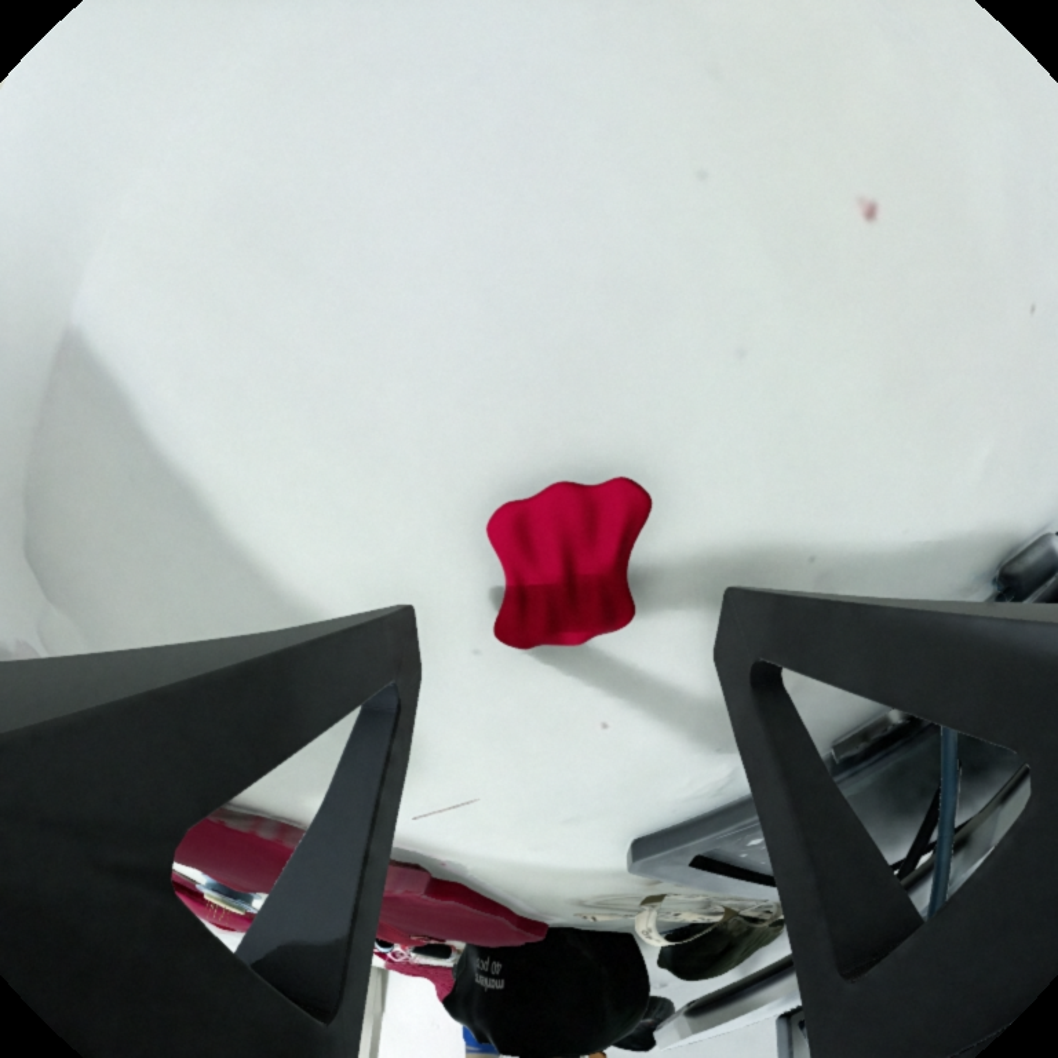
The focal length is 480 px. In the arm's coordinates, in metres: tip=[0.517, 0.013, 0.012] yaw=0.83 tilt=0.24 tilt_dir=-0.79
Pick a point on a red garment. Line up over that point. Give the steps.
Red garment: at (405, 922)
Going straight down, the gripper lands at: (568, 608)
Gap right in the picture ≈ -0.087 m
Gap up in the picture ≈ -0.280 m
Picture right, in the arm's axes = (cos(yaw), sin(yaw)) = (cos(0.83), sin(0.83)) = (0.675, 0.738)
Picture up, in the arm's axes = (-sin(yaw), cos(yaw)) = (-0.738, 0.675)
Move = gap right × picture right + gap up × picture up = -0.087 × (0.675, 0.738) + (-0.280) × (-0.738, 0.675) = (0.148, -0.253) m
Target = tip + move = (0.517, 0.013) + (0.148, -0.253) = (0.665, -0.240) m
Length of the move = √(0.148² + (-0.253)²) = 0.293 m
Lined up to begin with (within 0.02 m)? 0.293 ≥ 0.02, so no
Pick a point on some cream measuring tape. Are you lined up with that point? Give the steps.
Cream measuring tape: at (645, 929)
Going straight down, the gripper lands at: (568, 608)
Gap right in the picture ≈ 0.053 m
Gap up in the picture ≈ -0.213 m
Picture right, in the arm's axes = (cos(yaw), sin(yaw)) = (cos(0.83), sin(0.83)) = (0.675, 0.738)
Picture up, in the arm's axes = (-sin(yaw), cos(yaw)) = (-0.738, 0.675)
Move = gap right × picture right + gap up × picture up = 0.053 × (0.675, 0.738) + (-0.213) × (-0.738, 0.675) = (0.193, -0.105) m
Target = tip + move = (0.517, 0.013) + (0.193, -0.105) = (0.710, -0.092) m
Length of the move = √(0.193² + (-0.105)²) = 0.220 m
Lined up (within 0.02 m)? 0.220 ≥ 0.02, so no
